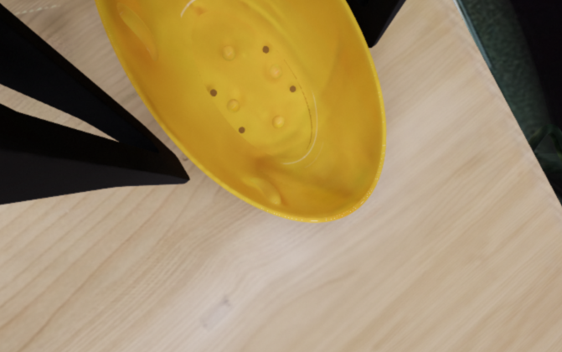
<question>How far away does pixel x=368, y=153 sit from the point where this was shot, in cm? Digits only.</question>
<answer>10.4</answer>
<question>Camera-to-pixel x=412, y=289 range, in cm? Digits only.</question>
<answer>16.6</answer>
<question>What distance separates pixel x=547, y=342 from the camera, in cm? Digits only.</question>
<answer>18.6</answer>
